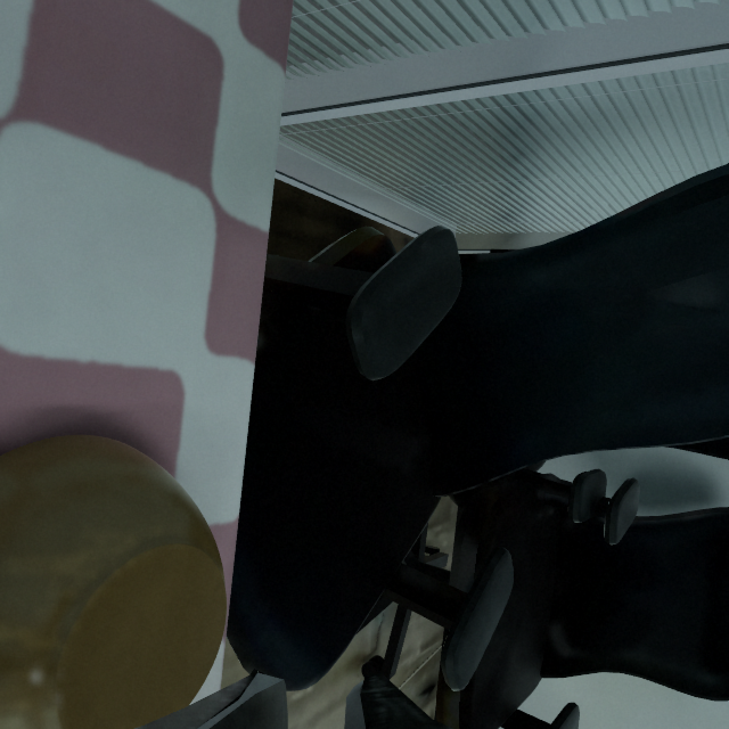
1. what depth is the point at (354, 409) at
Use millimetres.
935
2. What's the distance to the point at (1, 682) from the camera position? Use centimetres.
18.0
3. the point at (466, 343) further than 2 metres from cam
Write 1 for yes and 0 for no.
0
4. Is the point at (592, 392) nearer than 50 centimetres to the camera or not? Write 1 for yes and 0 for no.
0
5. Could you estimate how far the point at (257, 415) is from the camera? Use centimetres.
77.4
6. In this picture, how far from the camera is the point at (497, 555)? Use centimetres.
102.8
